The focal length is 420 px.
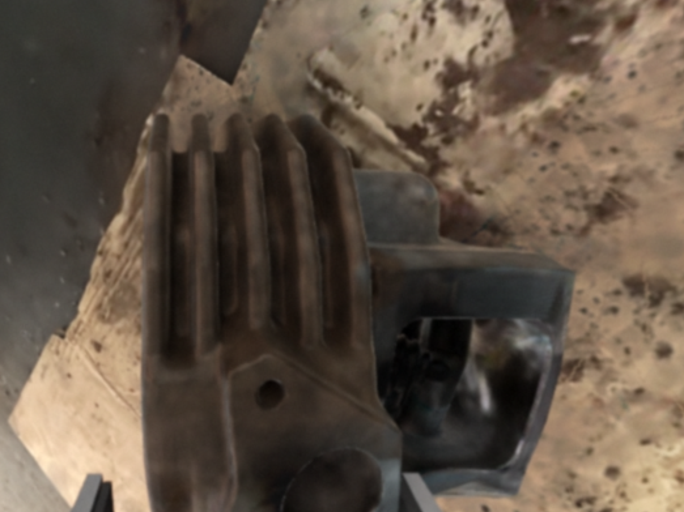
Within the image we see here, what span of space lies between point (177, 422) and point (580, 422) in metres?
0.23

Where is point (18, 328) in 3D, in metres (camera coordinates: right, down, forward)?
(-0.341, 0.080, 0.364)

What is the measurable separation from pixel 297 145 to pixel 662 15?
167 millimetres

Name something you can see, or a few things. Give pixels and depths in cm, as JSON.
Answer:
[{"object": "finned engine cylinder", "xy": [263, 421], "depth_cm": 9.1}]

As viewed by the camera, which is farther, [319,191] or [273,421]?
[319,191]

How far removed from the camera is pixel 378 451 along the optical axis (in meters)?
0.11

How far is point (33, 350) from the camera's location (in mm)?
369

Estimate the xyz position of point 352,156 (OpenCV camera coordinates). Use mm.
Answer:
(0, -56, 239)

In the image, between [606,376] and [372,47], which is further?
[606,376]

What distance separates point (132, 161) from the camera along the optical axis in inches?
10.83

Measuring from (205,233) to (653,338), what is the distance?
0.22 m

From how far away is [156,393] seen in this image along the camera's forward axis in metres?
0.09

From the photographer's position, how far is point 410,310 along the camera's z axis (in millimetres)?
139

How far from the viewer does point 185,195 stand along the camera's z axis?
117mm

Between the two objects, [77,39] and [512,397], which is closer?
[512,397]

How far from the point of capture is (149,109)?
0.26m

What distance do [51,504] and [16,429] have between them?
122 millimetres

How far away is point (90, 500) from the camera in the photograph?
0.296ft
